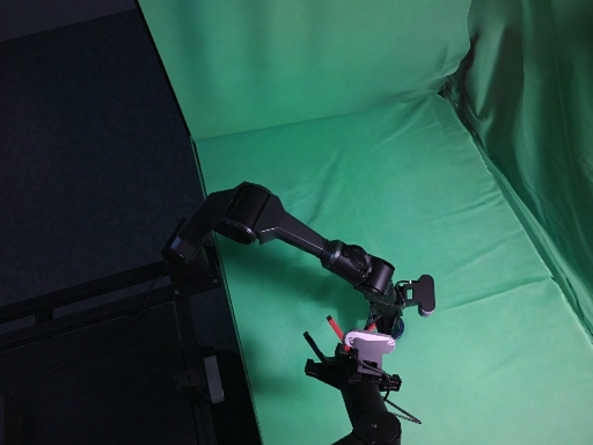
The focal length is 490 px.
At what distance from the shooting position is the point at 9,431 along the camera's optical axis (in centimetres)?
101.6

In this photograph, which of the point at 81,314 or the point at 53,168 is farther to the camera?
the point at 53,168

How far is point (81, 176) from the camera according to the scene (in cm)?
230.9

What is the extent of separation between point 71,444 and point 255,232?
64.2cm

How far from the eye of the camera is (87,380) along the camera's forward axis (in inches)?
43.62

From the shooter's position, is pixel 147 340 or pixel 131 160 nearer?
pixel 147 340

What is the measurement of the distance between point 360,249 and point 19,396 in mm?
852

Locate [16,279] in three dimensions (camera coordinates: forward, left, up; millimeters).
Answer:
(2054, 1168, -240)

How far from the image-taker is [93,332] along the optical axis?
1.17m

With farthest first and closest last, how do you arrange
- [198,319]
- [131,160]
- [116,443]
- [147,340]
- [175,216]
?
[131,160]
[175,216]
[198,319]
[147,340]
[116,443]

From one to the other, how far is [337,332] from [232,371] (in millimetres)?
848

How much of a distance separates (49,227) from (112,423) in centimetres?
138.1

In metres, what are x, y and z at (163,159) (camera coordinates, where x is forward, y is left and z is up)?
(2.326, 0.627, 0.299)

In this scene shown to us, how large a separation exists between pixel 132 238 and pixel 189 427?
123.2cm

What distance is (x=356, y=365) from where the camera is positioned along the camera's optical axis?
746mm

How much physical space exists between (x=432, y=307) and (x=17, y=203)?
2040 mm

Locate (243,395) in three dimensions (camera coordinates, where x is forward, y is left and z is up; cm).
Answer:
(156.0, 16.7, -54.9)

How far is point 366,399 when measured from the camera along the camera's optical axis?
27.79 inches

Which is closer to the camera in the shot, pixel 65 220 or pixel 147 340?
pixel 147 340

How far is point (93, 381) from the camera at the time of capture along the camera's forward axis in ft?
3.63

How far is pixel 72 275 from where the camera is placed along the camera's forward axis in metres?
2.05

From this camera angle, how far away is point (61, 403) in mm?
1086

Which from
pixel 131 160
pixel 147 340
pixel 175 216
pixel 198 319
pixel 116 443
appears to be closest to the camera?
pixel 116 443
